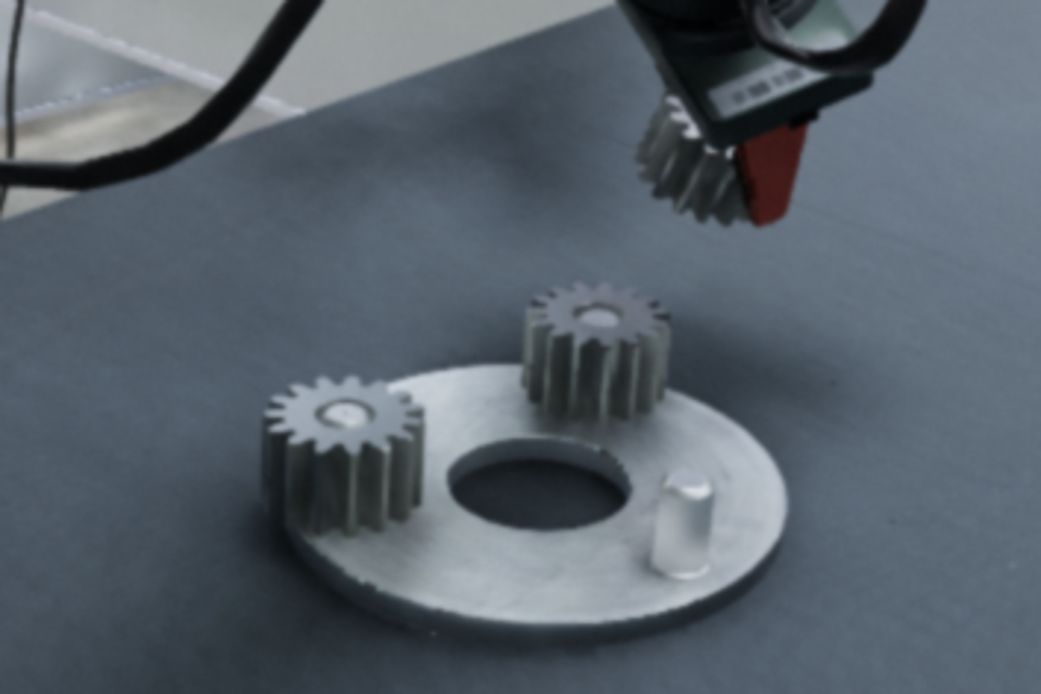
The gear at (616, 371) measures 42 mm across.
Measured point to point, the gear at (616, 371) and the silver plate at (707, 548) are 82 mm apart.
